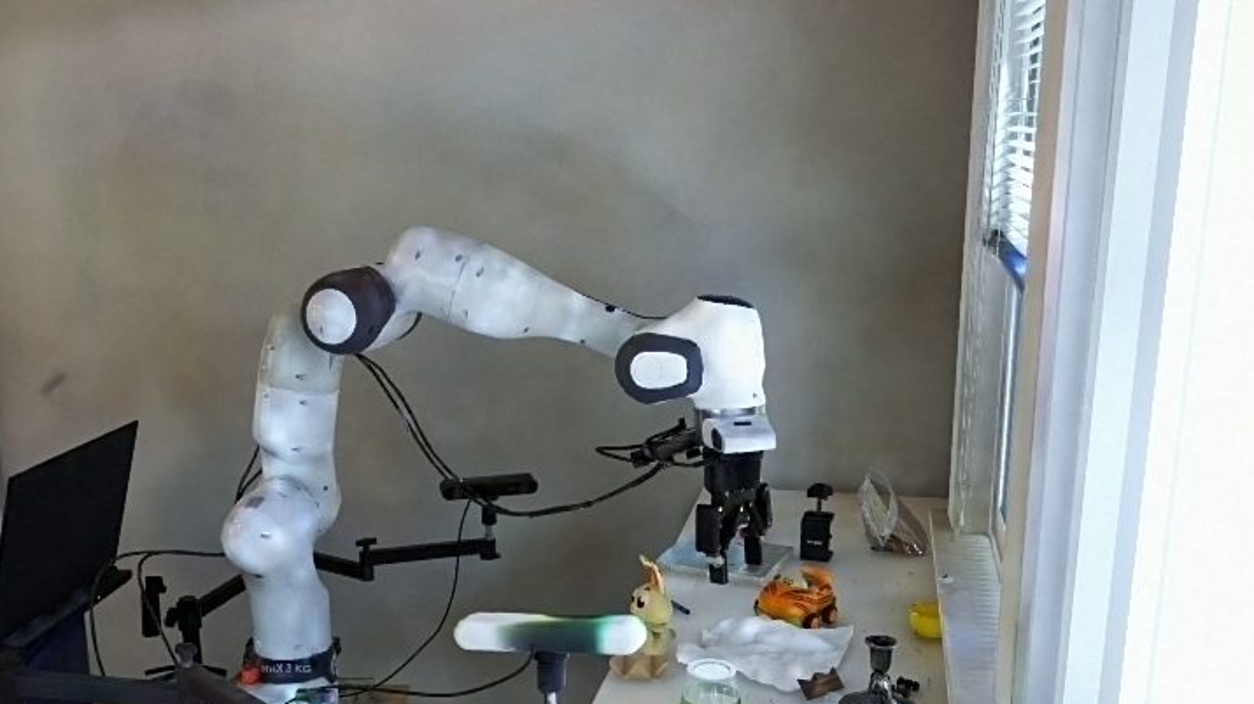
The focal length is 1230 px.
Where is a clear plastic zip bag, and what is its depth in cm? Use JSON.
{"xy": [883, 510], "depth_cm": 208.4}
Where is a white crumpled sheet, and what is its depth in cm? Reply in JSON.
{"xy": [774, 655], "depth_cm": 161.3}
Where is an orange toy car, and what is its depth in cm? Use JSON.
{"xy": [785, 599], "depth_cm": 169.3}
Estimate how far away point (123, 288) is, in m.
2.670
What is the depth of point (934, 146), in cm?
218.2
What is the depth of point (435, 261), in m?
1.514
